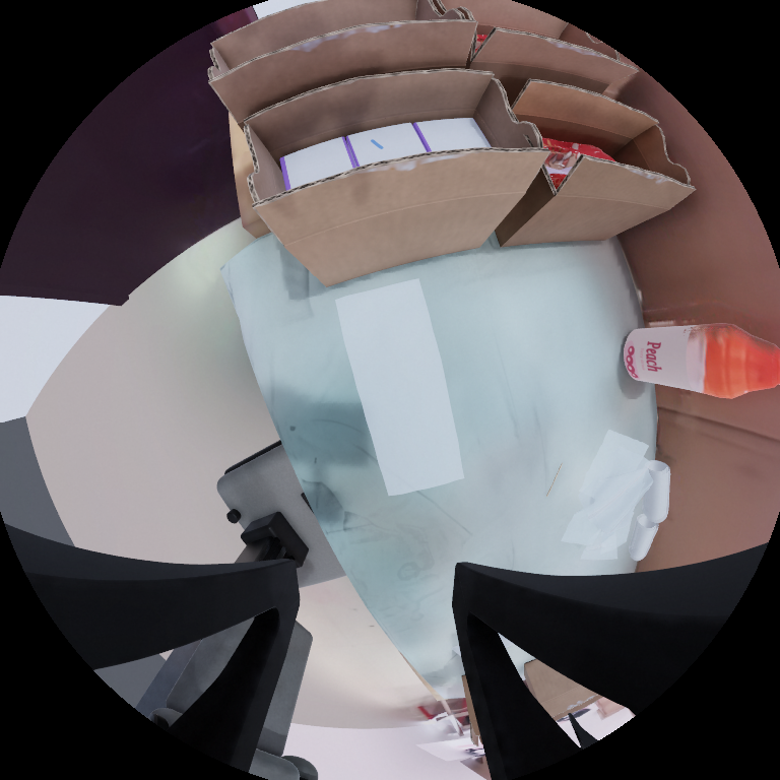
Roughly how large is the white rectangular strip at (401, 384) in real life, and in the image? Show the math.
True size ≈ 26.0 cm
Endpoints: (376, 288), (429, 488)
Size in the image = √((429 - 376)² + (488 - 288)²) = 207 px
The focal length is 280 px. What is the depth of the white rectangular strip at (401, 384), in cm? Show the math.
Distance from the camera = focal length · true size / size in the image = 280 · 26.0 / 207 = 35.2 cm
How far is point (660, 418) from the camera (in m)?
0.332
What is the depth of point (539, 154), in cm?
12.3
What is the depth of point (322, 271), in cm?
26.2
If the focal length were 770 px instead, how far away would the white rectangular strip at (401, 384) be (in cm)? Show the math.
Distance from the camera = focal length · true size / size in the image = 770 · 26.0 / 207 = 96.7 cm
